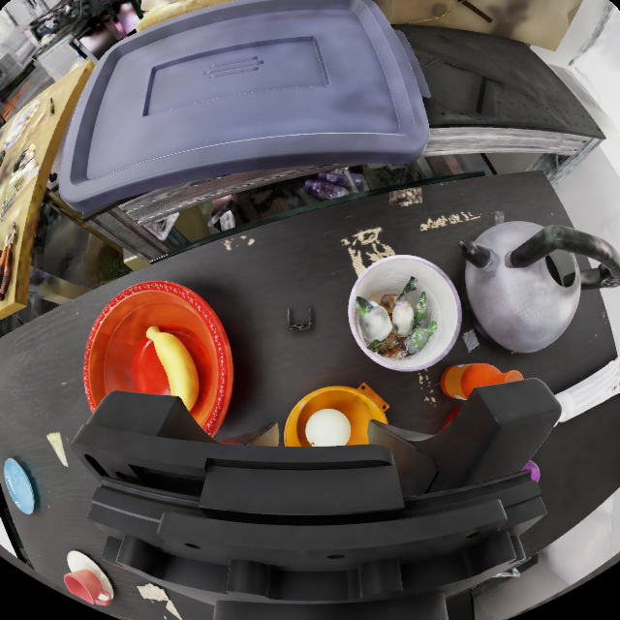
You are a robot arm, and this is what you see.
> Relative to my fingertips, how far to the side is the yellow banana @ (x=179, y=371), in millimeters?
Seen from the wrist camera, the yellow banana @ (x=179, y=371) is offset from the fingertips by 130 mm left.
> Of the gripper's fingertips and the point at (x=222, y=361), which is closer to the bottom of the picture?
The gripper's fingertips are closer to the bottom edge than the point at (x=222, y=361).
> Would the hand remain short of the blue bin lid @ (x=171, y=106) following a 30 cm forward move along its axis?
Nope.
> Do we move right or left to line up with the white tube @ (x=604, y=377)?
The lateral correction needed for the white tube @ (x=604, y=377) is to the right.
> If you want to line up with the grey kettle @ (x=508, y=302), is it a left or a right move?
From the hand's current position, the grey kettle @ (x=508, y=302) is to the right.
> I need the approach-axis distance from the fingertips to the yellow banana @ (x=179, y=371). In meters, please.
The yellow banana @ (x=179, y=371) lies ahead of the gripper tips, along the gripper axis, by 0.090 m.
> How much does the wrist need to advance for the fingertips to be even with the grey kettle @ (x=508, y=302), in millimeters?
In the gripper's forward direction, the gap from the tips to the grey kettle @ (x=508, y=302) measures 91 mm.
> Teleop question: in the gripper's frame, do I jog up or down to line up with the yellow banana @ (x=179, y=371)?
In the gripper's frame, the vertical direction toward the yellow banana @ (x=179, y=371) is down.
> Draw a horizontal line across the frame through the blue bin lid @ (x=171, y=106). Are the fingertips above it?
Nope.
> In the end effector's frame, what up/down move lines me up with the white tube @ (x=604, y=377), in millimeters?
The up/down offset of the white tube @ (x=604, y=377) from the tool axis, in gripper coordinates, is 49 mm down.
